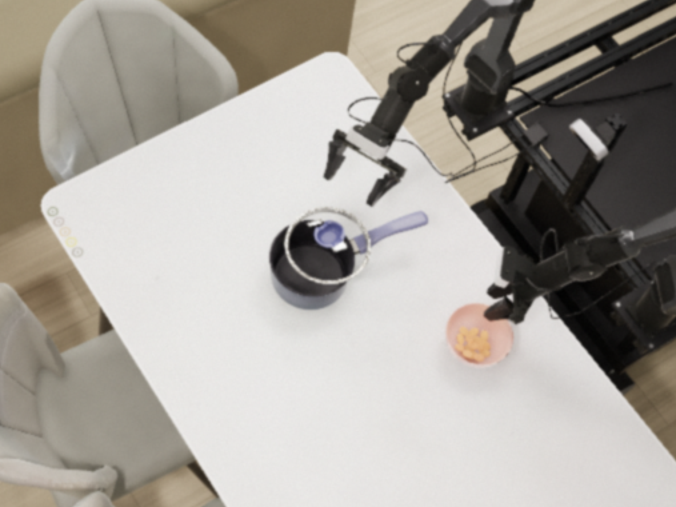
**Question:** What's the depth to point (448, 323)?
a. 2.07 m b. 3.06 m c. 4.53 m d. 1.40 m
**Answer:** a

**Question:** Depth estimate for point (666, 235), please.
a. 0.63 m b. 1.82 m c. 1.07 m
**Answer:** b

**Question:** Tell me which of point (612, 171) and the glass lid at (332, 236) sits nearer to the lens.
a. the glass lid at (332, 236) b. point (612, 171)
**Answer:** a

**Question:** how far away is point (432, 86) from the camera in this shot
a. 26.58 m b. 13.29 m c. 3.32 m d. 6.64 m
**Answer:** c

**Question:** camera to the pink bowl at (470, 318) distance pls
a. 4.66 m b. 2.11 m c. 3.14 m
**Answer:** b

